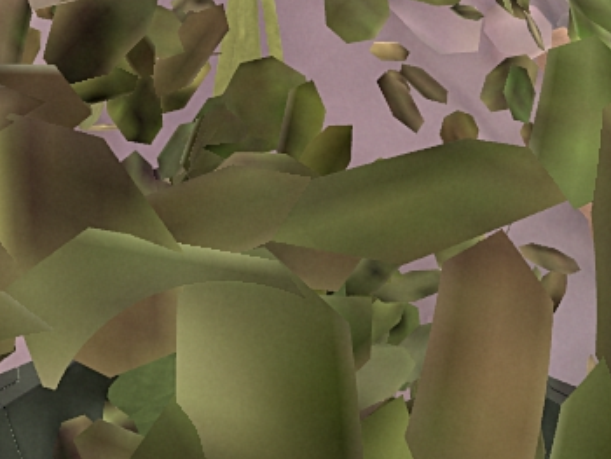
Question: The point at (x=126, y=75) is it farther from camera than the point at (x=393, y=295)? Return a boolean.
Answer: False

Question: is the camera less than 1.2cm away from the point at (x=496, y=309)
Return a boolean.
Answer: False

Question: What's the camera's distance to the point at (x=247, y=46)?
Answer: Looks like 12.7cm.

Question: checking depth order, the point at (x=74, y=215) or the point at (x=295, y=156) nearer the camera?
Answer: Pretty sure it's the point at (x=74, y=215).

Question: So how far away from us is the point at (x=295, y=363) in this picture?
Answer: The point at (x=295, y=363) sits about 1.9cm away.

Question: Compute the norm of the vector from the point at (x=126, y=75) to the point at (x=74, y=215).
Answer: That's roughly 5.3cm.

